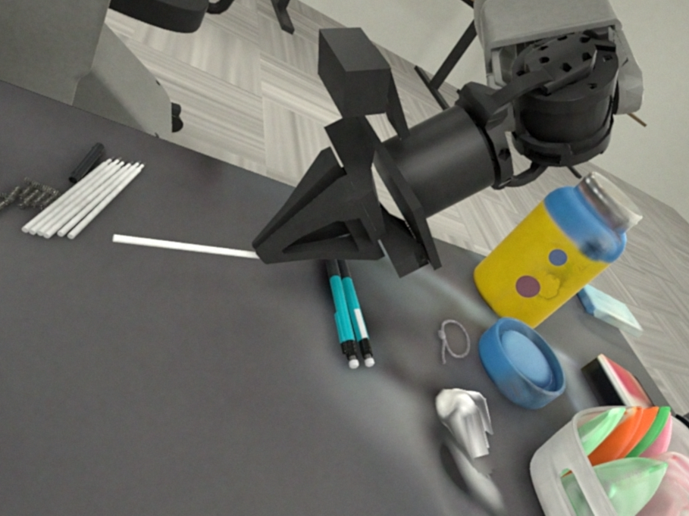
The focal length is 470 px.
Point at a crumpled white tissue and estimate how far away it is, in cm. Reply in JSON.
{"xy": [456, 408], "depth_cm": 37.4}
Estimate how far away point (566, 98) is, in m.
0.272
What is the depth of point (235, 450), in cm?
27.4
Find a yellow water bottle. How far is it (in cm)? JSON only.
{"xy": [555, 258], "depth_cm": 50.3}
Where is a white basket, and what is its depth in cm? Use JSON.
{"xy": [547, 465], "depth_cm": 37.5}
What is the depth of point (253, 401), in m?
0.302
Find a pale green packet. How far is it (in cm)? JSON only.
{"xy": [611, 418], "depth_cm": 35.4}
